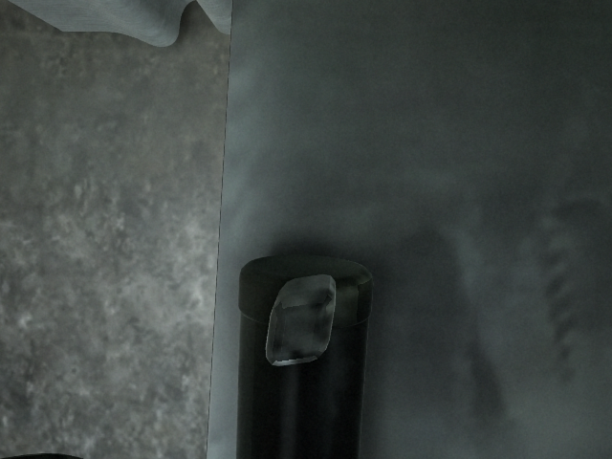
The spot at pixel (58, 80) and the dark cylinder at (311, 382) are 113.8 cm apart.
Of the two, the spot at pixel (543, 364) and the dark cylinder at (311, 382), the one nearest the camera is the dark cylinder at (311, 382).
The distance from the spot at pixel (543, 364) to the spot at pixel (32, 110) is 116.7 cm.
Measured point to point, the spot at pixel (256, 178) and the spot at pixel (69, 445) are 127.1 cm apart.
As the crow flies, the spot at pixel (609, 432) to the spot at pixel (24, 222) is 119.5 cm.
Between the spot at pixel (32, 110) and the spot at pixel (256, 178), the one that comes first in depth is the spot at pixel (256, 178).
Relative to the camera, the spot at pixel (58, 80) sits at a depth of 112.6 cm.
